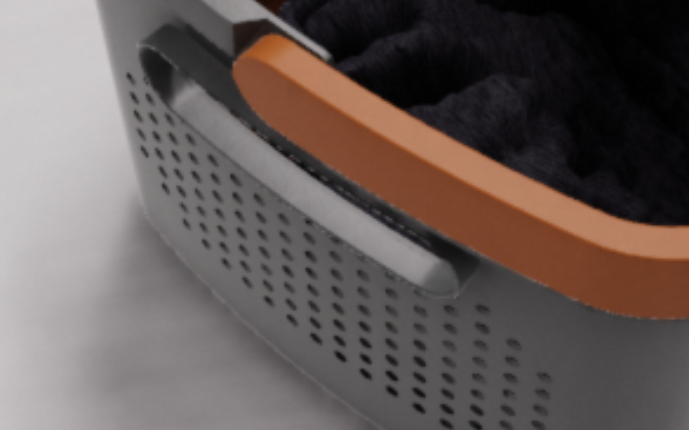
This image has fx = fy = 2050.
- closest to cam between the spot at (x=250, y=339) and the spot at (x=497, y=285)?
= spot at (x=497, y=285)
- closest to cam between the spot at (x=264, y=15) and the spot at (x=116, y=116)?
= spot at (x=264, y=15)
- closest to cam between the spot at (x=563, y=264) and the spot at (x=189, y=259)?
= spot at (x=563, y=264)
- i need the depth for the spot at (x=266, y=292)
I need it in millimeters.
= 657
